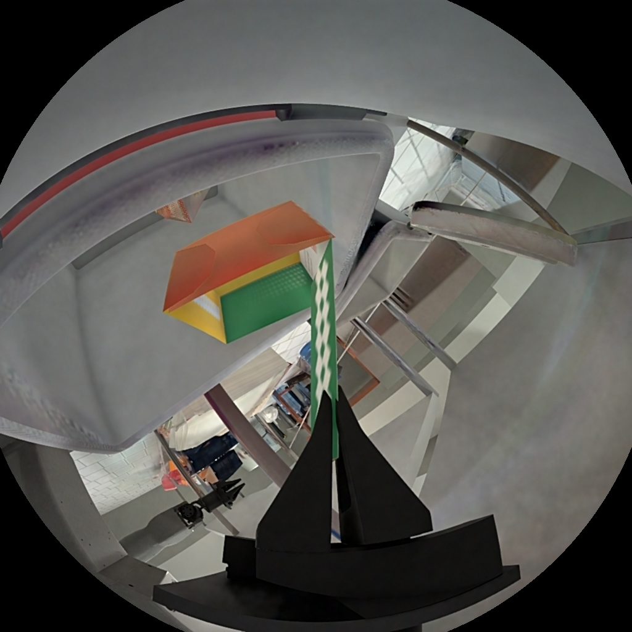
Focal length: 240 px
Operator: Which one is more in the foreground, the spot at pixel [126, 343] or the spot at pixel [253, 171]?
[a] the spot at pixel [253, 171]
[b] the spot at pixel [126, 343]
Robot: [a]
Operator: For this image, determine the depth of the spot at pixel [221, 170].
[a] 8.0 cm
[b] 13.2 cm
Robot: [a]
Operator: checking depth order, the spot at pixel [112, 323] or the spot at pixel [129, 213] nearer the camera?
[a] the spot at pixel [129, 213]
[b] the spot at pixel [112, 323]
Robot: [a]
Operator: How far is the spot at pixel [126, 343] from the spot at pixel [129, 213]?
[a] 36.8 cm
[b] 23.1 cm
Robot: [b]
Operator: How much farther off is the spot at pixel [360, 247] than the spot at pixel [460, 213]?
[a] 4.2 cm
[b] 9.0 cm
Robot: [b]
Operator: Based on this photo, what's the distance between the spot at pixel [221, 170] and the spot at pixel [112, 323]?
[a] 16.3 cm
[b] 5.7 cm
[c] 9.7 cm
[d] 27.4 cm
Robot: [d]
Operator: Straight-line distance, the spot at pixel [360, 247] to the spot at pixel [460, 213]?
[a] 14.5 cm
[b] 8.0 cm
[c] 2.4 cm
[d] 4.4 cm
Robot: [a]
